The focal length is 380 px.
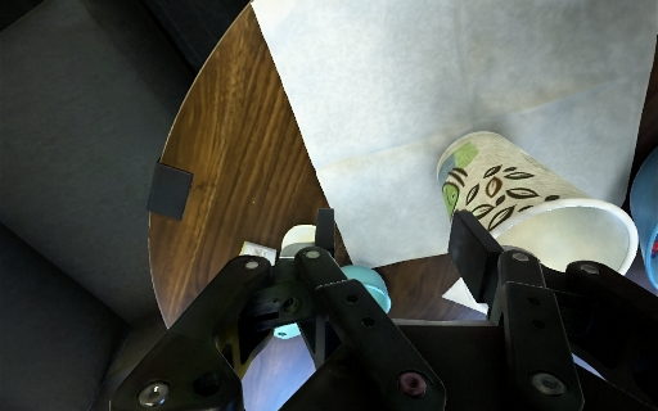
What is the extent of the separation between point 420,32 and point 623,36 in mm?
132

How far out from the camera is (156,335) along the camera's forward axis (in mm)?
1292

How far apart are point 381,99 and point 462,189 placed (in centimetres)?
8.3

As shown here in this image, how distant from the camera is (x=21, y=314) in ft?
3.499

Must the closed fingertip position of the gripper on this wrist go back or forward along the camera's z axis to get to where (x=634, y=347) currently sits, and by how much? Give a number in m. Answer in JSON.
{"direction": "back", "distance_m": 0.070}

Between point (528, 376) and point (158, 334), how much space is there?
142.2cm

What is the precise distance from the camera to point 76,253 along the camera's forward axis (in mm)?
1175

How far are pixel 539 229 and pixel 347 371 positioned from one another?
22.9cm

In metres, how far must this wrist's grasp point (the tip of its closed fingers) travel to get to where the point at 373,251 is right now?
0.177

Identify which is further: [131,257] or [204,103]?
[131,257]

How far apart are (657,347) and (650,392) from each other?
1.4 centimetres

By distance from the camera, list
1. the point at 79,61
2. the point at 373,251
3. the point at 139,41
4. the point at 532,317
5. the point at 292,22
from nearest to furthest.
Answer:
the point at 532,317 < the point at 292,22 < the point at 373,251 < the point at 79,61 < the point at 139,41

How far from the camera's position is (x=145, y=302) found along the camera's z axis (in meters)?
1.300

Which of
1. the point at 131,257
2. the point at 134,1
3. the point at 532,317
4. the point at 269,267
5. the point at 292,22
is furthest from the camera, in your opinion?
the point at 131,257

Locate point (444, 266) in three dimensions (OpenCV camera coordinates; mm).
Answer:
(109, 58, 361)

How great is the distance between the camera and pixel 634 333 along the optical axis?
100 mm

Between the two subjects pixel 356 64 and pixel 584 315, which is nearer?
pixel 584 315

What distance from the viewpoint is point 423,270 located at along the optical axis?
14.29 inches

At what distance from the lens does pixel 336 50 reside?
24.5 cm

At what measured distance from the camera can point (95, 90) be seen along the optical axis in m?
0.914

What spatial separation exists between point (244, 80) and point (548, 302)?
22.4 cm

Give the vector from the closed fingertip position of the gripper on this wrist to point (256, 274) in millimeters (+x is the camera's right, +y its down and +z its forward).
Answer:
(-48, 10, -61)

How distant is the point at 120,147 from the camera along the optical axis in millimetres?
991

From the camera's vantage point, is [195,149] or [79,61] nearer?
[195,149]

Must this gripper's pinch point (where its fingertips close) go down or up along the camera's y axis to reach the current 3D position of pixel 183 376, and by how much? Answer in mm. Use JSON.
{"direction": "down", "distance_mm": 25}

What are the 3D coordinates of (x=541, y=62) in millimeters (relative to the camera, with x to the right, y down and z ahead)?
(142, -95, 254)

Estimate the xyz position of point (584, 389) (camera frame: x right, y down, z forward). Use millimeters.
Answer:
(52, 38, 78)
